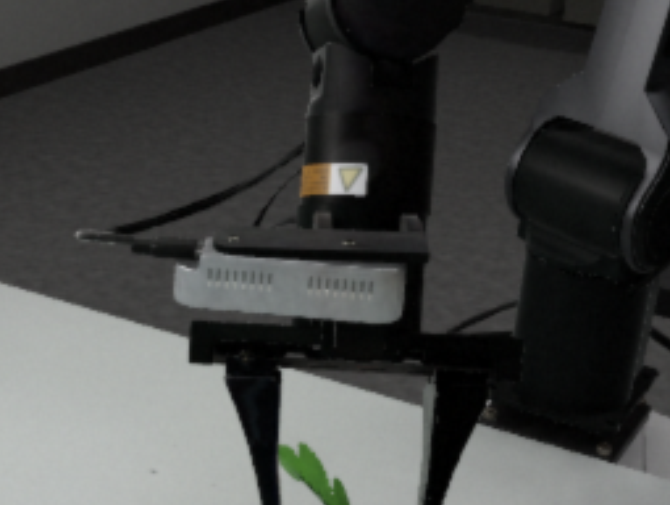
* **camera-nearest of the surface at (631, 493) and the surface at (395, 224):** the surface at (395, 224)
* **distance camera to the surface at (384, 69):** 627 mm
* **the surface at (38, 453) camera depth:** 776 mm
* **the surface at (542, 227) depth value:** 827 mm
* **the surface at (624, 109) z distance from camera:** 785 mm
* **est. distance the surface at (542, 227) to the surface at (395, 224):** 220 mm
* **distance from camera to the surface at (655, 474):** 840 mm
